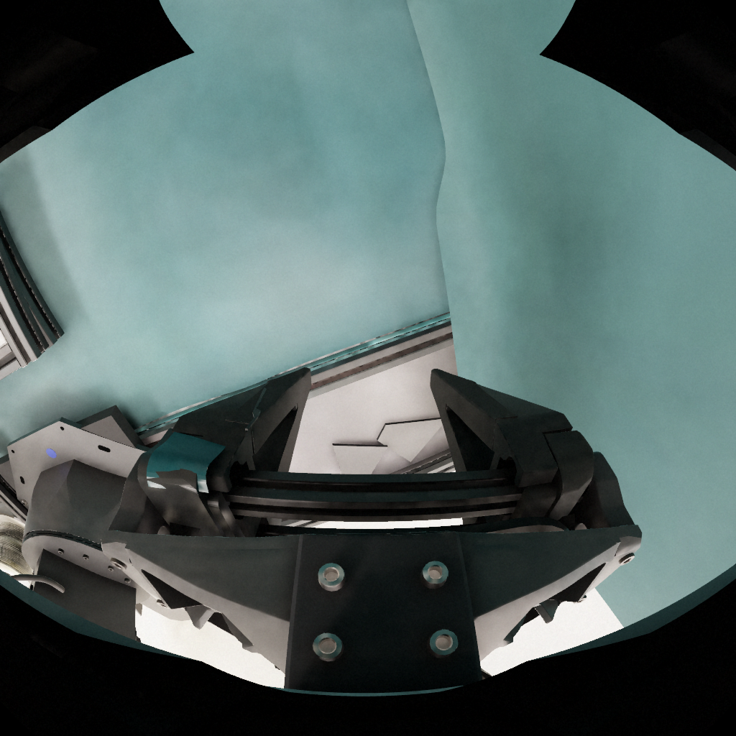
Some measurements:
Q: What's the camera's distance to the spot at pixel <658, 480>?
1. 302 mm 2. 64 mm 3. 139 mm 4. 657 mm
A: 3.
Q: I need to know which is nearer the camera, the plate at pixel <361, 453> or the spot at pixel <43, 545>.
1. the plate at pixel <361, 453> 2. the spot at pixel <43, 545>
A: 2.
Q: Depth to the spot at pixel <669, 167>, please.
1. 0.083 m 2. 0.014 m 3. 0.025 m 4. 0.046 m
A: 1.
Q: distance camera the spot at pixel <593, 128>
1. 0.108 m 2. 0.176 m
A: 1.
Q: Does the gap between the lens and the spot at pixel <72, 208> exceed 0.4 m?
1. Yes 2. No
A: 2.
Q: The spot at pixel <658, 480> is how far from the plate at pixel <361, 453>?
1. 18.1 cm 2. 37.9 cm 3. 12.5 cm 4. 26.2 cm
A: 4.
